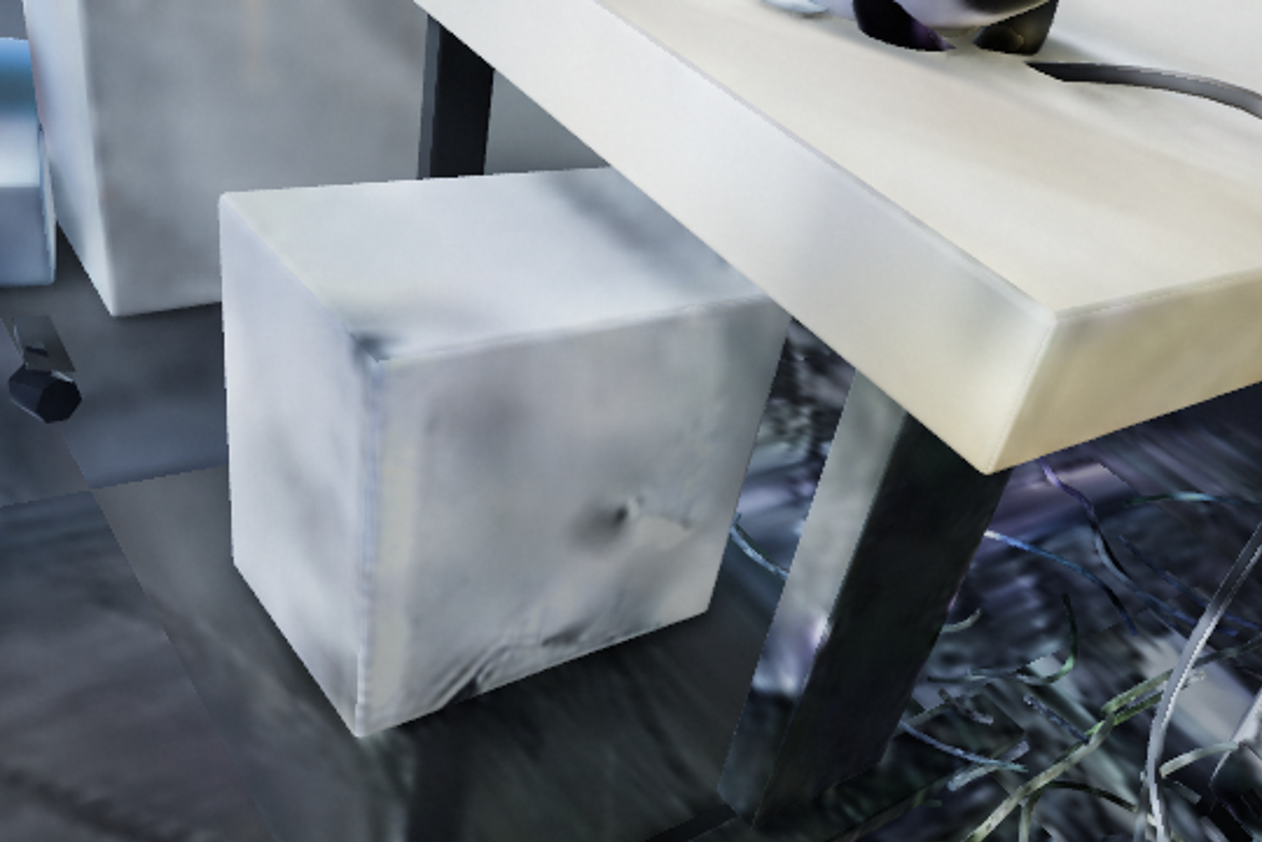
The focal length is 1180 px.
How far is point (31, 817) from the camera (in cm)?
88.5
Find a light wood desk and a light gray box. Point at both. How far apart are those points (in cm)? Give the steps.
Light wood desk: at (982, 293), depth ≈ 18.6 cm
Light gray box: at (494, 445), depth ≈ 89.3 cm
Difference across the image ≈ 23.3 cm
Depth difference = 89.3 − 18.6 = 70.7 cm
Distance = √(difference across the image² + depth difference²) = √(23.3² + 70.7²) = 74.4 cm
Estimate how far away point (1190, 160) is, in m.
0.263
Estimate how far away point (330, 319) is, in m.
0.812
